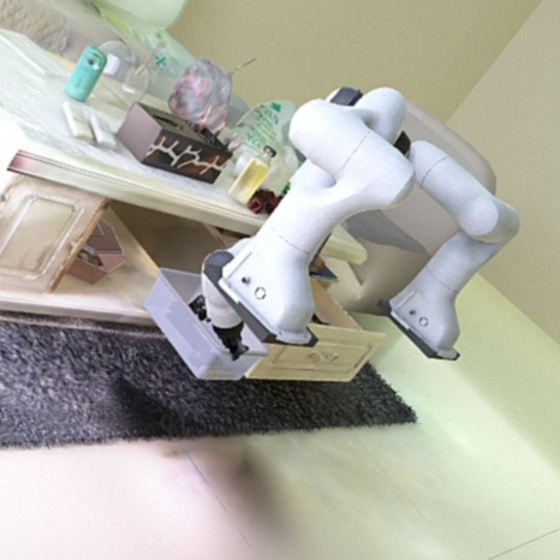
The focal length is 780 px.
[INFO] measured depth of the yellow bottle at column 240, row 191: 2.0 metres
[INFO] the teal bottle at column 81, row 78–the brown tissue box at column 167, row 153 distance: 0.3 metres
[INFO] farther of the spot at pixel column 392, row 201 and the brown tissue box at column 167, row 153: the brown tissue box at column 167, row 153
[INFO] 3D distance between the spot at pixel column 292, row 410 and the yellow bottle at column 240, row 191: 0.7 metres
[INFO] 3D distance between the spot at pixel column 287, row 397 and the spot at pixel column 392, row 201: 1.1 metres
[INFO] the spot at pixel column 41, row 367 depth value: 1.7 metres
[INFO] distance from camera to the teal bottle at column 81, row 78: 1.9 metres
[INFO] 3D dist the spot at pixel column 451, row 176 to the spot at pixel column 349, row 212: 0.7 metres
